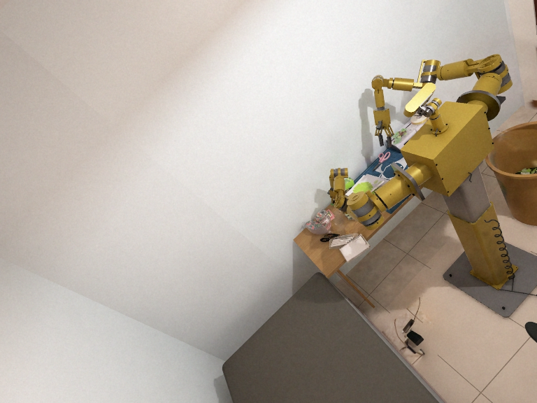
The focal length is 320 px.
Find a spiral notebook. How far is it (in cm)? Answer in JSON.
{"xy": [360, 243], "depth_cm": 194.5}
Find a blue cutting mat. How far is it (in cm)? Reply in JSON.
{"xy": [394, 158], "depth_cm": 222.2}
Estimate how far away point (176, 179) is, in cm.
181.2
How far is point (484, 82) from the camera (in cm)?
140.7
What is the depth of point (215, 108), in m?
1.73
